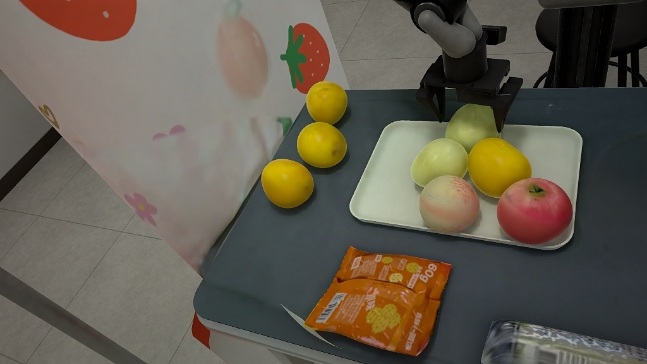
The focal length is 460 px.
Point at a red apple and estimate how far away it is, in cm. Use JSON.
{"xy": [529, 218], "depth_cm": 54.9}
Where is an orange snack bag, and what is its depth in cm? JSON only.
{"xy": [373, 304], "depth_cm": 56.8}
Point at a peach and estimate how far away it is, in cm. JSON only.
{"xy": [452, 205], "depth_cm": 59.7}
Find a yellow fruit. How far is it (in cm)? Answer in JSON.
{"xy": [294, 191], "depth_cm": 72.0}
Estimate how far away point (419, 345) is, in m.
0.531
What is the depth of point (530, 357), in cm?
47.0
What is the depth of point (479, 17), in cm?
227.4
